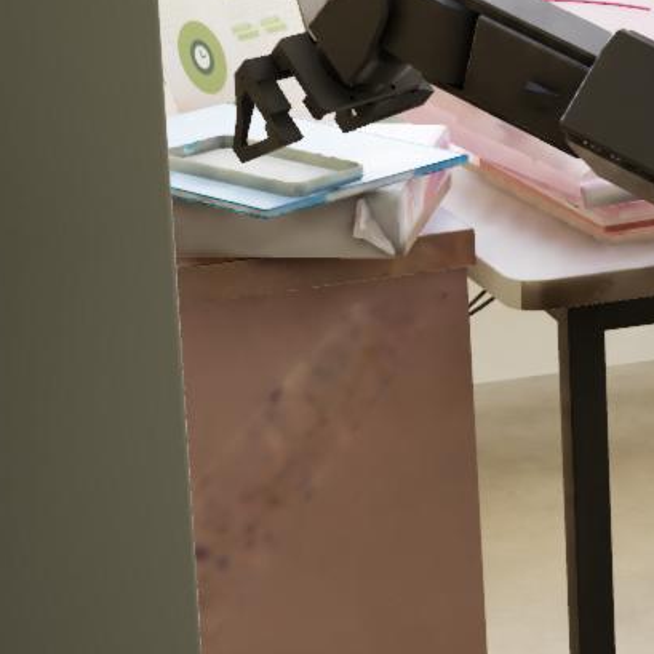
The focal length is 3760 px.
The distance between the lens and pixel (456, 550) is 2.93 m.
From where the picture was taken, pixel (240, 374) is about 2.84 m away.
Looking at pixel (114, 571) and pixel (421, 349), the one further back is pixel (421, 349).
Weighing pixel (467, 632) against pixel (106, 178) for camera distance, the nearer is pixel (106, 178).
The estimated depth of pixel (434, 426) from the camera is 2.90 m.
